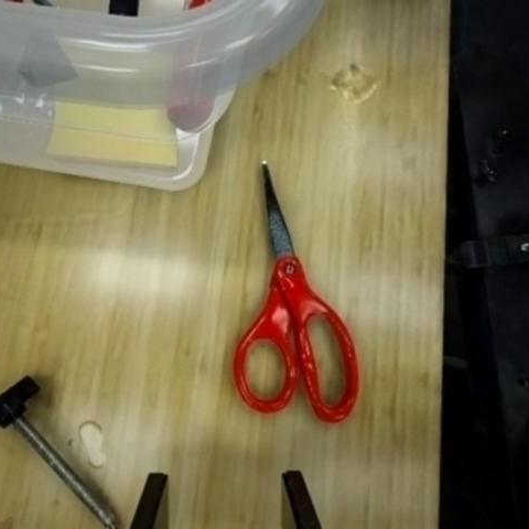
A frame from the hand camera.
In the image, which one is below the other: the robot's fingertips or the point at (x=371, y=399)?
In the image, the robot's fingertips are below the point at (x=371, y=399).
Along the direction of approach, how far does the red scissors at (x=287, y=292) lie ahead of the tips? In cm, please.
6.3 cm forward.
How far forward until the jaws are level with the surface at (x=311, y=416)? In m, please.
I'd say 0.068 m.
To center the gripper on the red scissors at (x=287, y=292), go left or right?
Right, no doubt.
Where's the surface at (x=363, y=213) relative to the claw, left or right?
That's right.
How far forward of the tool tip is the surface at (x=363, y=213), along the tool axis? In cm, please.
Roughly 8.3 cm ahead of the tips.
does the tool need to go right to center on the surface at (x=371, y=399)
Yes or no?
Yes
